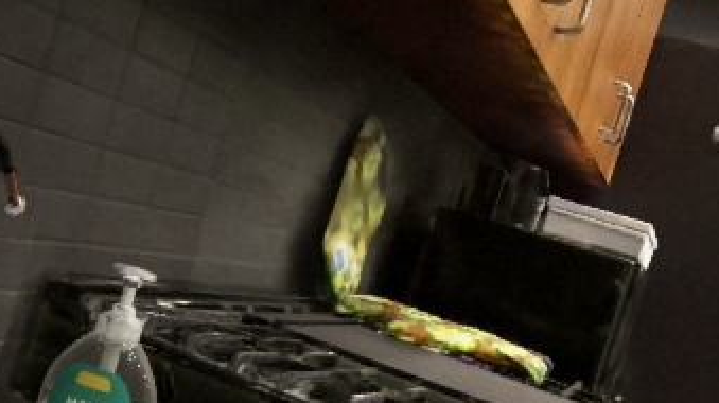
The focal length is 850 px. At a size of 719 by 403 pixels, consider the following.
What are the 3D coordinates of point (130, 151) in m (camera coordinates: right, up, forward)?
(-0.228, 0.048, 0.882)

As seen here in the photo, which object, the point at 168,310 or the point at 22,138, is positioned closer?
the point at 22,138

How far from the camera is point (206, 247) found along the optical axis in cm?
105.6

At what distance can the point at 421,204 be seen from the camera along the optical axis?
1539 mm

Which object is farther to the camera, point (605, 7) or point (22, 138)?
point (605, 7)

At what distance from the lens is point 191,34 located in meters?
0.923

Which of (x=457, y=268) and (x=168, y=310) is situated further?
(x=457, y=268)

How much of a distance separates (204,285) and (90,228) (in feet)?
0.792

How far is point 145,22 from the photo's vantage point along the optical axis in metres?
0.853

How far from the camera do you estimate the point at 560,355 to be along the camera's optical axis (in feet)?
4.637

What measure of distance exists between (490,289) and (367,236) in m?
0.259

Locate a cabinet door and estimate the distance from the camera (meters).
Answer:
[601,71], 1.497 meters

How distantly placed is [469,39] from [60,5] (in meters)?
0.520

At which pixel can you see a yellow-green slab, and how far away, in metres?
[372,151], 1.346 metres

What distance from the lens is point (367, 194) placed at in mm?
1340

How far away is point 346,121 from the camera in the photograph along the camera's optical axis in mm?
1319

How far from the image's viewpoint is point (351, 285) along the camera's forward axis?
1.323m

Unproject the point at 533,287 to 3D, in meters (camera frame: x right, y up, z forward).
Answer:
(0.300, -0.148, 1.446)

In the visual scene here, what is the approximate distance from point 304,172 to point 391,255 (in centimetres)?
36.6
